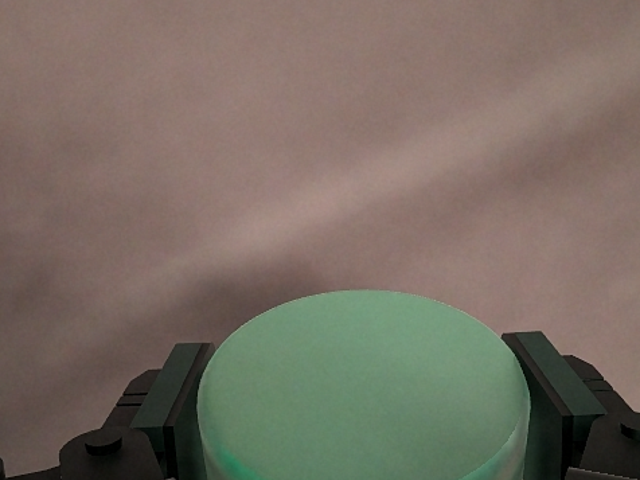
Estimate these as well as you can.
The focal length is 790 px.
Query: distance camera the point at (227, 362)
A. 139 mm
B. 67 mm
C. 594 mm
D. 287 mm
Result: A
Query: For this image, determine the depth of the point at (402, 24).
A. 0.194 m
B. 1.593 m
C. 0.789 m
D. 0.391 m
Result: A
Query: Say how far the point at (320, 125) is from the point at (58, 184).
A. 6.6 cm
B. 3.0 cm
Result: A
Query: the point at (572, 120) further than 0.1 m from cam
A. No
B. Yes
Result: B
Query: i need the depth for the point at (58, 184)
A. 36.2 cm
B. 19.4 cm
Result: B
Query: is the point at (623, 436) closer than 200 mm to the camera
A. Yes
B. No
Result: A
